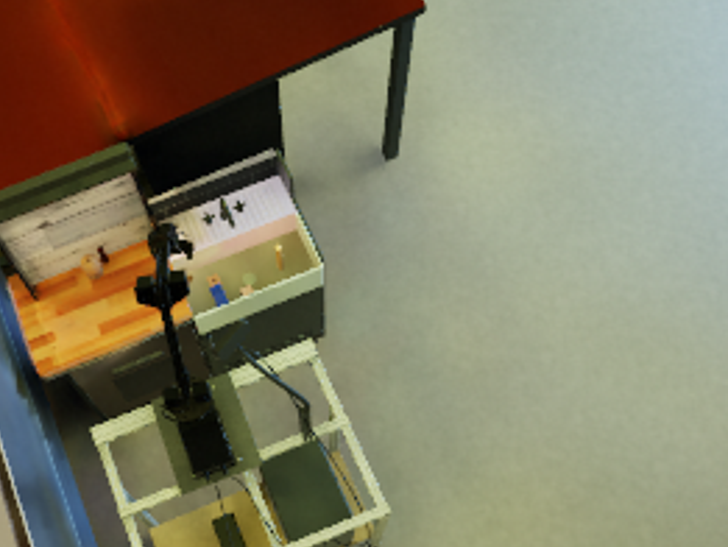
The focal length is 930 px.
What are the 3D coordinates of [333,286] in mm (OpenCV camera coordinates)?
(-97, 39, 2838)

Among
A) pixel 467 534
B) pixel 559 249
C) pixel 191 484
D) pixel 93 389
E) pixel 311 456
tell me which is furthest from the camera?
pixel 559 249

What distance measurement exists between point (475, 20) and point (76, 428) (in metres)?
1.890

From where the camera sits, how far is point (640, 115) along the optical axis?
311.9cm

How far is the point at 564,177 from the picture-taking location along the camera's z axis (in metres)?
3.018

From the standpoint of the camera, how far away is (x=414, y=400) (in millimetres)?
2698

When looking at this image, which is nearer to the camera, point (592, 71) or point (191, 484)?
point (191, 484)

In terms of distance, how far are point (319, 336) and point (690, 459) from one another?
106.3 centimetres

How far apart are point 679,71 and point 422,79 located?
81.5 cm

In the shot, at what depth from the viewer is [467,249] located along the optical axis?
9.526ft

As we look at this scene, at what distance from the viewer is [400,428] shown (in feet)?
8.735

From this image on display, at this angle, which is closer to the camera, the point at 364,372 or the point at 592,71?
the point at 364,372

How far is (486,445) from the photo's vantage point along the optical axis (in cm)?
265.3

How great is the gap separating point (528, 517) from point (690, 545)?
1.355ft

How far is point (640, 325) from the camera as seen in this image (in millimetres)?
2820

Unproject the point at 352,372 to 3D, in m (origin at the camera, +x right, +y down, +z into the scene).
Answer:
(-0.036, 0.290, 2.726)

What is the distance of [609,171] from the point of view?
3031 mm

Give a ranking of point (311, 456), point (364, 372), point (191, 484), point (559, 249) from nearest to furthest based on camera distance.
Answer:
point (191, 484) → point (311, 456) → point (364, 372) → point (559, 249)

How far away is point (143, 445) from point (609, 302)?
142.1 centimetres

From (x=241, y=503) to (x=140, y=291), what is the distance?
0.834m

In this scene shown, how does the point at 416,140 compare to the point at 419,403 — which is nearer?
the point at 419,403

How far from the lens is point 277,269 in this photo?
2.364 m

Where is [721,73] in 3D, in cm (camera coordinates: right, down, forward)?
(112.6, -63.4, 319.2)
